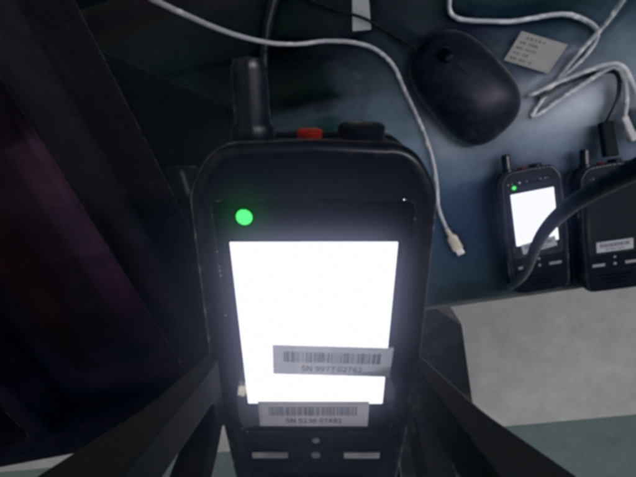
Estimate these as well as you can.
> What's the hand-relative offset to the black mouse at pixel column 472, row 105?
139 mm right / 51 mm up / 265 mm forward
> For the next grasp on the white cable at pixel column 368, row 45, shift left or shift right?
right
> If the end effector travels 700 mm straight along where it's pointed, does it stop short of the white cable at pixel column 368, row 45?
no
